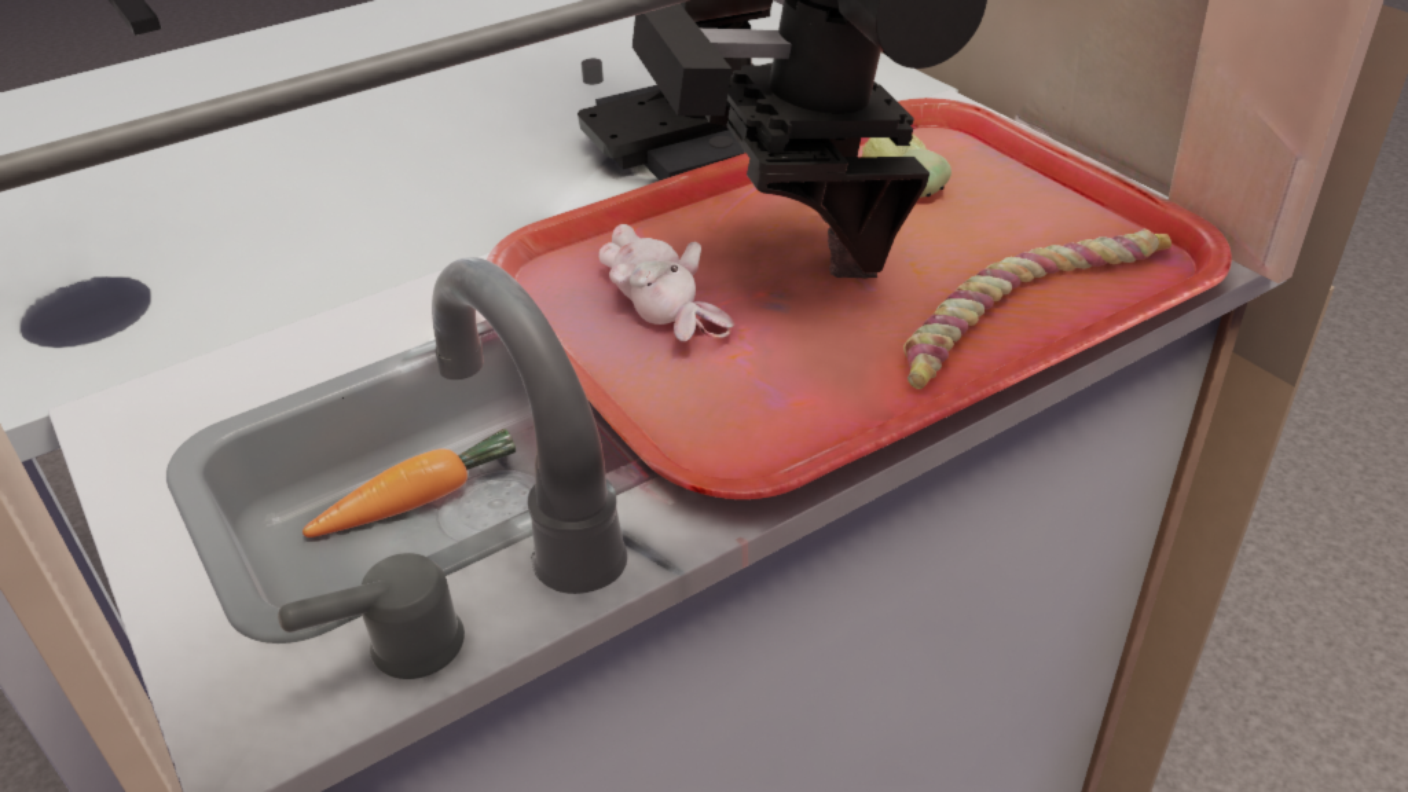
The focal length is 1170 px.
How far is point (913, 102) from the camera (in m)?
0.889
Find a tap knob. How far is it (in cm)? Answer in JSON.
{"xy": [409, 601], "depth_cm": 49.0}
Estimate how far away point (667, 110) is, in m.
0.885
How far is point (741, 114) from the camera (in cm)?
63.2
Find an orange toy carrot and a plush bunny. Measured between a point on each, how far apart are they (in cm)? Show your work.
Orange toy carrot: pixel (440, 475), depth ~ 66.7 cm
Plush bunny: pixel (653, 293), depth ~ 68.2 cm
Difference in the image plane ~ 16.0 cm
Depth difference = 68.2 - 66.7 = 1.5 cm
Distance = sqrt(difference in the image plane**2 + depth difference**2) = sqrt(16.0**2 + 1.5**2) = 16.1 cm
